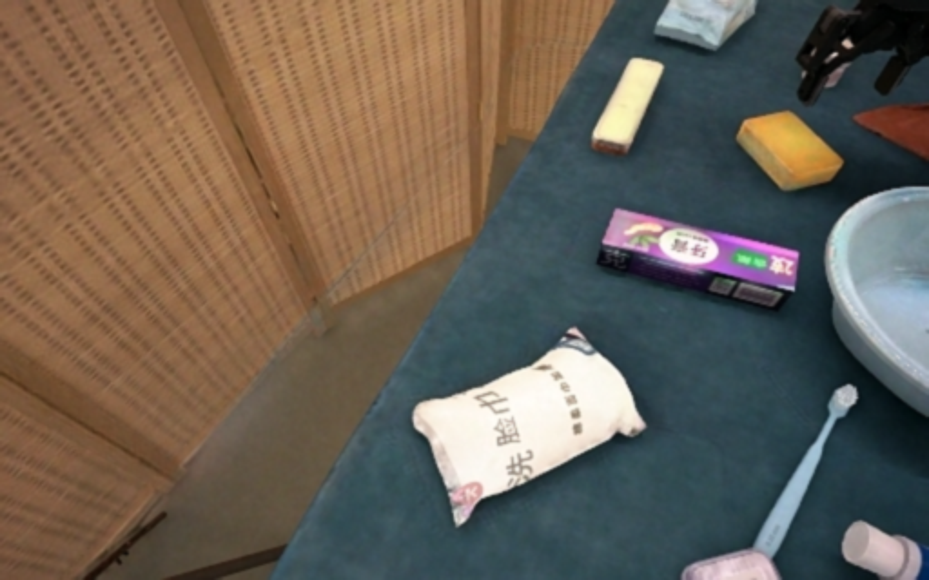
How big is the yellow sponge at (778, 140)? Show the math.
True size ≈ 11.4 cm
Opposite edges: (755, 117), (820, 182)
Apparent size = √((820 − 755)² + (182 − 117)²) = 92 px
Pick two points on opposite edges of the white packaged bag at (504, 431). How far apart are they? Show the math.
True size ≈ 17.9 cm
Opposite edges: (437, 465), (620, 375)
Apparent size = √((620 − 437)² + (465 − 375)²) = 204 px
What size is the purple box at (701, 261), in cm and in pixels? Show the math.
True size ≈ 18.8 cm
Opposite edges: (604, 238), (794, 283)
Apparent size = √((794 − 604)² + (283 − 238)²) = 195 px
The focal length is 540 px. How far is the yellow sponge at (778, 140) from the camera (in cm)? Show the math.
Distance from the camera = focal length × true size ÷ apparent size = 540 × 11.4 ÷ 92 = 66.9 cm
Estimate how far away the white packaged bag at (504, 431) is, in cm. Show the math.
Distance from the camera = focal length × true size ÷ apparent size = 540 × 17.9 ÷ 204 = 47.4 cm
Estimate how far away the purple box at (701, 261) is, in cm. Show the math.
Distance from the camera = focal length × true size ÷ apparent size = 540 × 18.8 ÷ 195 = 52.1 cm
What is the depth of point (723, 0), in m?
0.805
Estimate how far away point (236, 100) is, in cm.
92.0
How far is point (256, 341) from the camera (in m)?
1.268
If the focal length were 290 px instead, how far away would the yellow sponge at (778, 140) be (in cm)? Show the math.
Distance from the camera = focal length × true size ÷ apparent size = 290 × 11.4 ÷ 92 = 35.9 cm
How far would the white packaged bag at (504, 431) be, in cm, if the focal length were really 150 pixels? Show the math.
Distance from the camera = focal length × true size ÷ apparent size = 150 × 17.9 ÷ 204 = 13.2 cm
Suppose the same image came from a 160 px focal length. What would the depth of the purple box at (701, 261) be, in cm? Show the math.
Distance from the camera = focal length × true size ÷ apparent size = 160 × 18.8 ÷ 195 = 15.4 cm
